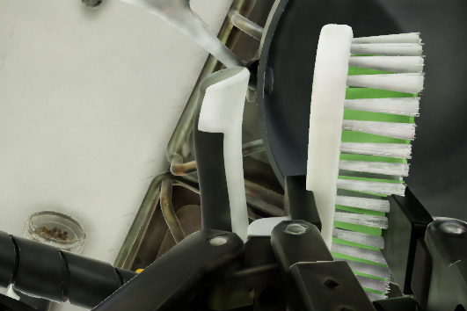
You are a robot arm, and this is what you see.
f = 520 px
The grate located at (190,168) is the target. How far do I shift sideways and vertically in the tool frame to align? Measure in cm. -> You'd move 6.4 cm to the left and 4.0 cm down.
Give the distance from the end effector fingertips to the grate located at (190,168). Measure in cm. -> Estimated at 16.4 cm.
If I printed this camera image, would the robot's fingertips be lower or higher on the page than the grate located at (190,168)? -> In the camera image, the robot's fingertips appear lower than the grate located at (190,168).
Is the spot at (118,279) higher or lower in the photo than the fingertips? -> The spot at (118,279) is lower in the photo.
